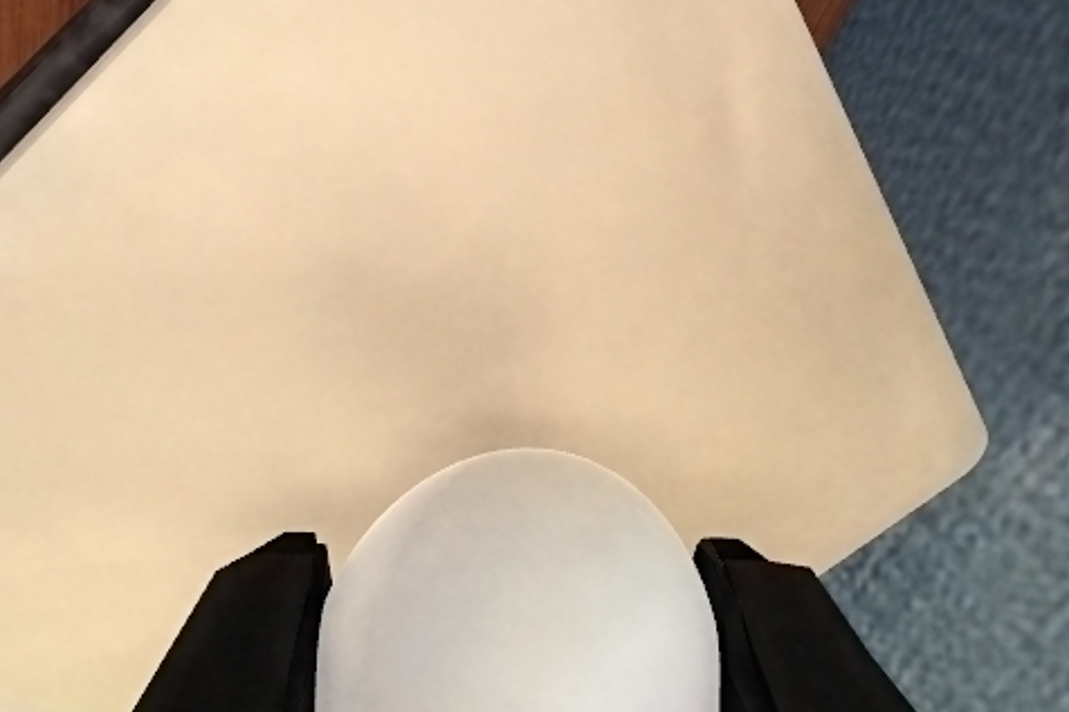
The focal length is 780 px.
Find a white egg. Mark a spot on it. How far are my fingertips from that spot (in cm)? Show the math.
Where the fingertips would meet: pixel (503, 593), depth ≈ 9.2 cm
White egg: pixel (528, 679), depth ≈ 6.3 cm
Forward = object depth - fingertip depth = 6.3 - 9.2 = -2.9 cm
Right of the fingertips ≈ 0.0 cm
Down from the fingertips ≈ -0.2 cm
Total distance = √(forward² + right² + down²) = √((-2.9)² + 0.0² + (-0.2)²) = 2.9 cm
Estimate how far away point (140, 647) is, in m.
0.119
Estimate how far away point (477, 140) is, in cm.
8.9
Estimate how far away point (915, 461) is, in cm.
14.3
